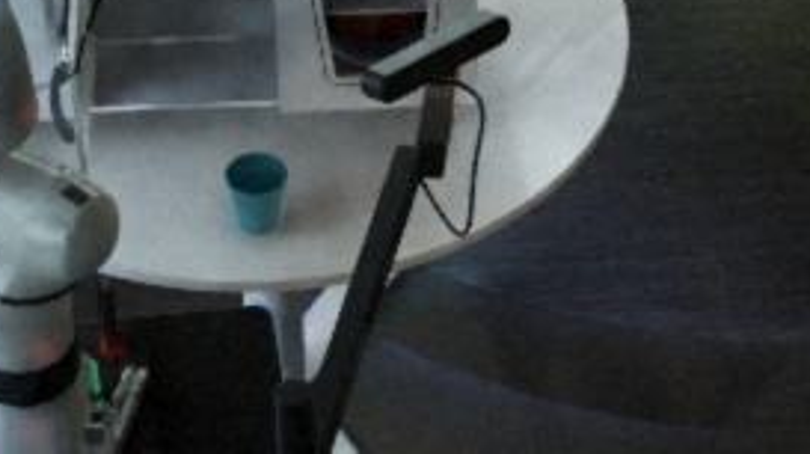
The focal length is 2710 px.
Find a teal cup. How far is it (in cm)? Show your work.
Location: (265, 185)
Opposite edges: (256, 151), (256, 233)
Size in pixels = 233 - 151 = 82 px
Actual size ~ 10.4 cm
Distance = focal length * actual size / size in pixels = 2710 * 10.4 / 82 = 343.7 cm
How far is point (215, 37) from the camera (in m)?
3.43
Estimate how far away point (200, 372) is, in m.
3.08
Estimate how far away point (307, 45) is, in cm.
342.4
